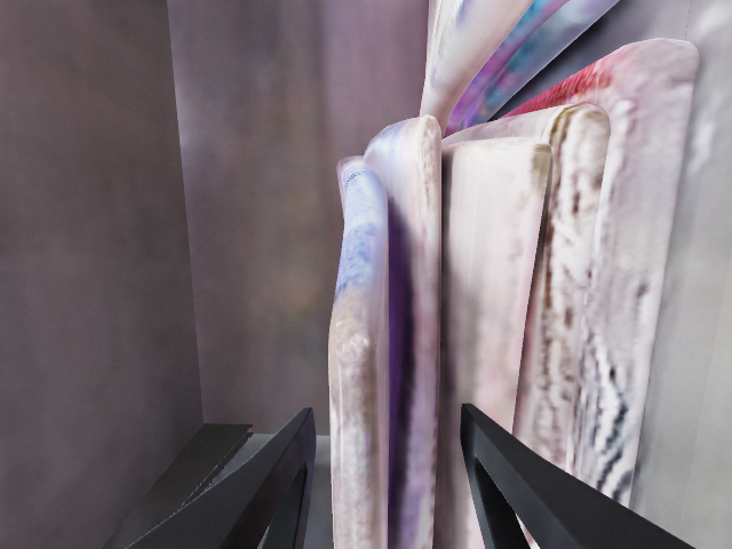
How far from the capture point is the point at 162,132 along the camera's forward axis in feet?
1.37

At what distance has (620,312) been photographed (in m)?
0.11

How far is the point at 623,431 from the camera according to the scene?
11.7 cm

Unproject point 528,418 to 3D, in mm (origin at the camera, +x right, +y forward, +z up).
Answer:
(61, 127, -54)

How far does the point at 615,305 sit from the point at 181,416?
52.1 cm

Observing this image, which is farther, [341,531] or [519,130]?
[519,130]

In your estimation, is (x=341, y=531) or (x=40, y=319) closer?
(x=341, y=531)

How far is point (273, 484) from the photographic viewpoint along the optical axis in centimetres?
6.9

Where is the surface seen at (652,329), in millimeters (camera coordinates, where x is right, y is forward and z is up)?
(94, 111, -18)

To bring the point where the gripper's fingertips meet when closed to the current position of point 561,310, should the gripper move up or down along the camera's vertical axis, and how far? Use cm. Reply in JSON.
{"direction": "up", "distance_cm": 3.4}

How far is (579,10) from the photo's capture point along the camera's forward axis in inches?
5.03

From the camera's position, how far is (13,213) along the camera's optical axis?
0.806ft

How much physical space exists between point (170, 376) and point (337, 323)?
0.46 metres

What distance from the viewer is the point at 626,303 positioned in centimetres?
10.9

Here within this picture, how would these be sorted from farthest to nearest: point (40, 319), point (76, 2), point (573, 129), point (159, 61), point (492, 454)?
point (159, 61), point (76, 2), point (40, 319), point (573, 129), point (492, 454)

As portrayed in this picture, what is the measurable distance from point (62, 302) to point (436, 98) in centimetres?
33.8

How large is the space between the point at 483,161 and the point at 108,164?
1.226ft

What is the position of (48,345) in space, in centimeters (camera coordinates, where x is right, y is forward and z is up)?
(-25.6, 27.4, -5.8)

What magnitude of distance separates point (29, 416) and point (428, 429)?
312 millimetres

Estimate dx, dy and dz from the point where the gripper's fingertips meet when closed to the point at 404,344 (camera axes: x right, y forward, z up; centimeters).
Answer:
(0.9, 3.2, 1.7)

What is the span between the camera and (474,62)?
0.17 meters

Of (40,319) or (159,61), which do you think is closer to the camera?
(40,319)

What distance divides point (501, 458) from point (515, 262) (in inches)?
2.40

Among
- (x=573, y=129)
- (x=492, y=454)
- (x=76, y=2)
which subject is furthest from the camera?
(x=76, y=2)

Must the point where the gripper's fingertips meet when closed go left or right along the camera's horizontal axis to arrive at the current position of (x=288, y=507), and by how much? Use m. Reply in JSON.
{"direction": "left", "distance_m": 0.027}

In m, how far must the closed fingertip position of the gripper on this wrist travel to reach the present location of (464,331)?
0.04

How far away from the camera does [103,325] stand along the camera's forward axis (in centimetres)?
32.9
